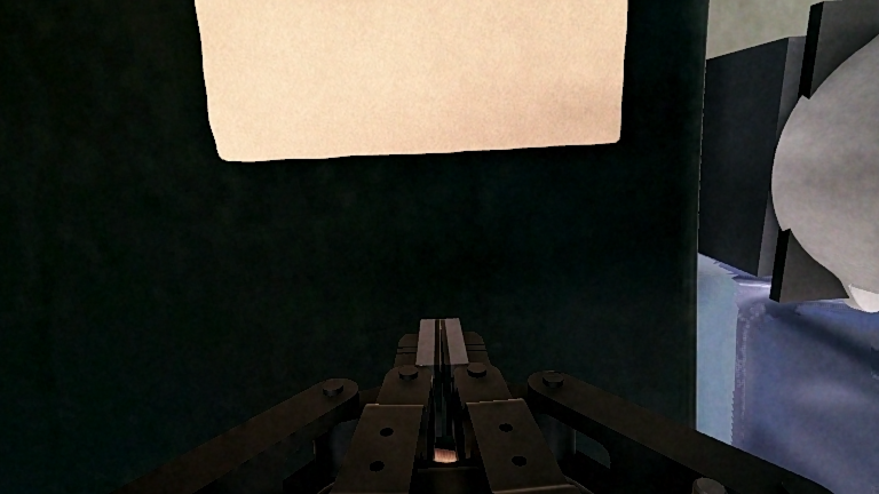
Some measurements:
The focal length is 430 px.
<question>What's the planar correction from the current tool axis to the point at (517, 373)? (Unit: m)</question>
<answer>Right: 0.05 m; down: 0.07 m</answer>
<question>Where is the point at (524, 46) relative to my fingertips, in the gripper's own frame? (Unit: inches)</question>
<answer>Right: 2 in; up: 5 in; forward: 4 in</answer>
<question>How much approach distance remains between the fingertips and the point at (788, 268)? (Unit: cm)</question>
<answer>About 11 cm</answer>
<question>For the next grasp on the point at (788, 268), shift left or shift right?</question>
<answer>Right</answer>
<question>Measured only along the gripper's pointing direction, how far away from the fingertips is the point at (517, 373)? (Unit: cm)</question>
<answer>About 12 cm</answer>
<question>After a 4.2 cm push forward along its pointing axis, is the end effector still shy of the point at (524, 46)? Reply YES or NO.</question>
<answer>YES</answer>
